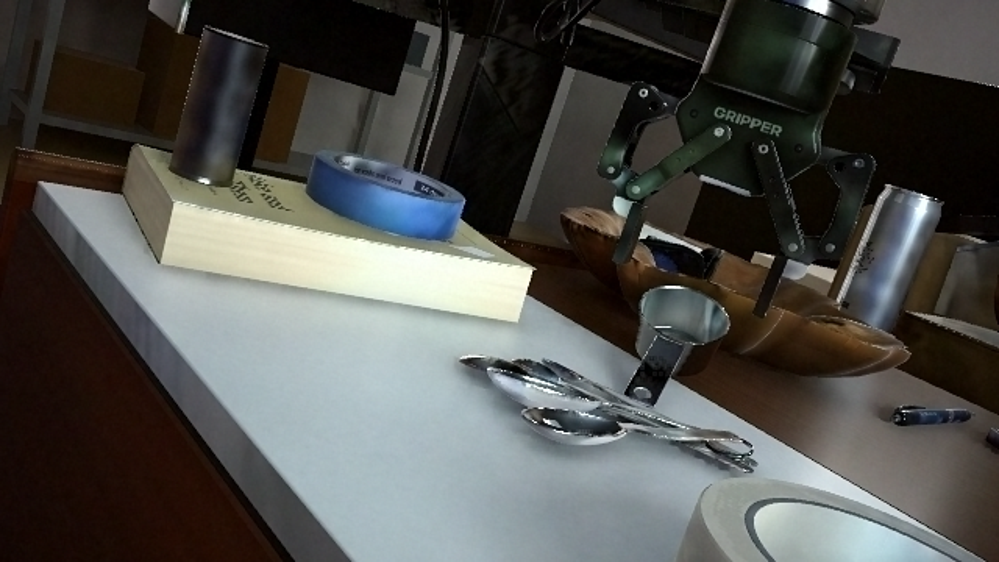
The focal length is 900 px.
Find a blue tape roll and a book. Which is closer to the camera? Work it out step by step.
Blue tape roll: at (378, 200), depth ≈ 50.2 cm
Book: at (284, 252), depth ≈ 45.4 cm
Depths: 45.4 < 50.2
Answer: book
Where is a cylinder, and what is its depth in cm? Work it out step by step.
Pixel: (205, 105)
Opposite edges: (197, 182), (237, 34)
Apparent size = √((237 - 197)² + (182 - 34)²) = 153 px
Physical size ≈ 7.9 cm
Distance from the camera = focal length × physical size / apparent size = 900 × 7.9 / 153 = 46.5 cm
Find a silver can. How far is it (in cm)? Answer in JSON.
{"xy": [896, 209], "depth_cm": 80.7}
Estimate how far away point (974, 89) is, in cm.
207.7
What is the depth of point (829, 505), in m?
0.27
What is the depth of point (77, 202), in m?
0.49
